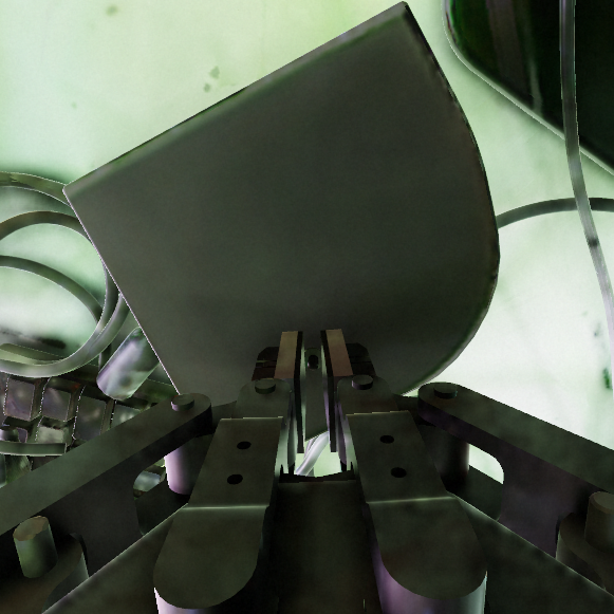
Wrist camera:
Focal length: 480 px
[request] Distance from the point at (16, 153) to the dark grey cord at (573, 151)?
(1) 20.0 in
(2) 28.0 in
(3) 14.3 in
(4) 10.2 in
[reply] (4) 10.2 in
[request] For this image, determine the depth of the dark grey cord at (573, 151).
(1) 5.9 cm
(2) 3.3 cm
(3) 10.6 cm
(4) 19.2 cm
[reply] (4) 19.2 cm
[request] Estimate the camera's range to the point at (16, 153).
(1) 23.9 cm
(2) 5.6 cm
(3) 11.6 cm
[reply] (1) 23.9 cm
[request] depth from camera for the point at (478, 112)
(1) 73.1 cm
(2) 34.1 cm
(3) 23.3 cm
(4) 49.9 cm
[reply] (3) 23.3 cm
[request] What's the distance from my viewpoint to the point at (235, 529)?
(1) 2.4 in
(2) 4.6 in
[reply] (1) 2.4 in
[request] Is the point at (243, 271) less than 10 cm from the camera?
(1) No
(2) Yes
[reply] (1) No
